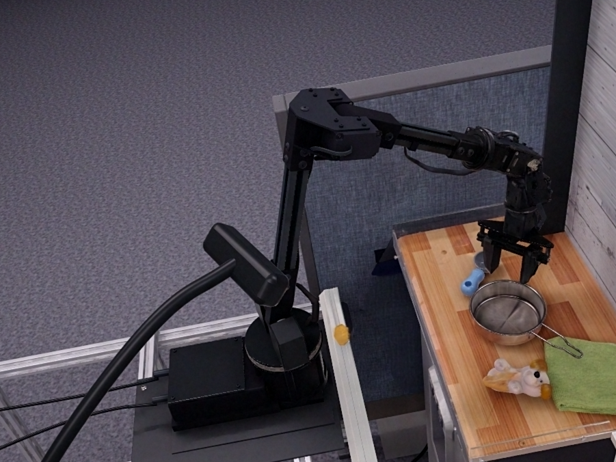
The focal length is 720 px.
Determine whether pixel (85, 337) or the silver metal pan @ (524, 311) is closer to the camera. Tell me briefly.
Should be the silver metal pan @ (524, 311).

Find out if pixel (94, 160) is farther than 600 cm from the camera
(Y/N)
N

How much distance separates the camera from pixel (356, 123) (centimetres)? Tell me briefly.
69.0 cm from the camera.

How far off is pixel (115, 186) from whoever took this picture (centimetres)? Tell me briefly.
The depth is 237.8 cm.

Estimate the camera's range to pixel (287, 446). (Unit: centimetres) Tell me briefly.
Pixel (287, 446) sits about 86.1 cm away.

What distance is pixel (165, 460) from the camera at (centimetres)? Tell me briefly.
The depth is 86.9 cm.

